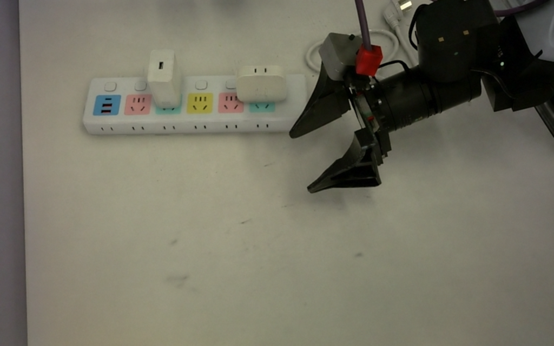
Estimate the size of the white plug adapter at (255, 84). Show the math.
Physical span ≈ 6.4 cm
Edge pixels: (235, 84), (286, 84)
Span in the image = 286 - 235 = 51 px
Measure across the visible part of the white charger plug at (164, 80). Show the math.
Physical span ≈ 7.6 cm
Edge pixels: (164, 49), (164, 107)
Span in the image = 107 - 49 = 58 px
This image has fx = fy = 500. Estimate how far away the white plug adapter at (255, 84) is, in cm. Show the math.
Distance from the camera = focal length * physical span / span in the image = 500 * 6.4 / 51 = 62.7 cm
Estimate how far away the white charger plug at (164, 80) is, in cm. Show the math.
Distance from the camera = focal length * physical span / span in the image = 500 * 7.6 / 58 = 65.5 cm
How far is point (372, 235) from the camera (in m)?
0.618
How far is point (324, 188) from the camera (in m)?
0.582
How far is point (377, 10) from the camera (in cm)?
80.4
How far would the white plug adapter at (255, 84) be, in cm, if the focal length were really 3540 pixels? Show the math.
Distance from the camera = focal length * physical span / span in the image = 3540 * 6.4 / 51 = 444.2 cm
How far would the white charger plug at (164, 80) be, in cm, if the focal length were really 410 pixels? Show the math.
Distance from the camera = focal length * physical span / span in the image = 410 * 7.6 / 58 = 53.7 cm
